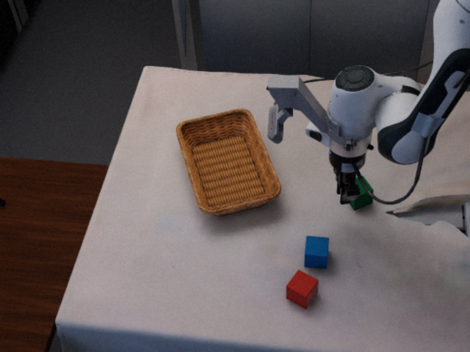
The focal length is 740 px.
The physical width of the blue block @ (313, 244) comes out to 0.05 m.
In reality, the brown wicker basket is 0.19 m wide.
The distance separating the brown wicker basket @ (232, 181) and the red block @ (295, 290) is roughly 0.36 m.
The blue block @ (313, 244) sits 1.58 m from the camera.
The distance from the camera to the brown wicker basket is 1.76 m.
